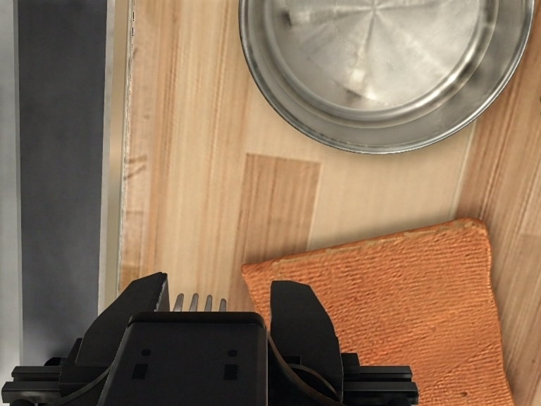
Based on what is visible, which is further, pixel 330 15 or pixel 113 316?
pixel 330 15

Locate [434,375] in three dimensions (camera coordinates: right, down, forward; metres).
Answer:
(0.074, 0.077, 0.288)

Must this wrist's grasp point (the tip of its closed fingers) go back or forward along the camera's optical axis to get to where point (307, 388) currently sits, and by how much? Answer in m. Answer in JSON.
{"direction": "back", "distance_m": 0.066}

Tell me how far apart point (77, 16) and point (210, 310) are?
1.828 feet

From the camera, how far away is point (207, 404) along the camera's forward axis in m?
0.10

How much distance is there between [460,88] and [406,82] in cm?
2.0

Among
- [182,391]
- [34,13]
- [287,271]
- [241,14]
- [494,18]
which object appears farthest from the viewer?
[34,13]

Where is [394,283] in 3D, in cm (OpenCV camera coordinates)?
(5.2, 3.4, 27.0)

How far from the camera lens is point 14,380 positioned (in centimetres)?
15.9

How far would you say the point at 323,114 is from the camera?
9.77 inches

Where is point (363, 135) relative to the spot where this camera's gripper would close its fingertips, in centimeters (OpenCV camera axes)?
(4.9, -5.7, 4.0)

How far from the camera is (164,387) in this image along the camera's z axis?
0.11 meters

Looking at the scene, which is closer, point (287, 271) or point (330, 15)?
point (330, 15)

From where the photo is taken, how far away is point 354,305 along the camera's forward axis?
10.79 inches

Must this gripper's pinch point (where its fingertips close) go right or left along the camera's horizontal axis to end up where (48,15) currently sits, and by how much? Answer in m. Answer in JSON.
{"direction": "left", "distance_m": 0.237}

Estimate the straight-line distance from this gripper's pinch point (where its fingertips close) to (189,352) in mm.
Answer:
83

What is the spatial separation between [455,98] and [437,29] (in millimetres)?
26

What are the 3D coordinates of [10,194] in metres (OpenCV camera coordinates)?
(-0.251, -0.008, 0.624)

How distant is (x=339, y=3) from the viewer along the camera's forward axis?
0.773ft

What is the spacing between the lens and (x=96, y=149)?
2.581 ft

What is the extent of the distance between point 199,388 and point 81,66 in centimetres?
70.4

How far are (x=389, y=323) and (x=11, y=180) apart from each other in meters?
0.46

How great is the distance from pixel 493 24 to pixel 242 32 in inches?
3.70

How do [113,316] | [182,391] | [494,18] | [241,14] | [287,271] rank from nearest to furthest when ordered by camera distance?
[182,391] → [113,316] → [241,14] → [494,18] → [287,271]

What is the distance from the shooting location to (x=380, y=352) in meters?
0.28

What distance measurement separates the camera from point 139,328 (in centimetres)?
12.3

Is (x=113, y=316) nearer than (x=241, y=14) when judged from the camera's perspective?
Yes
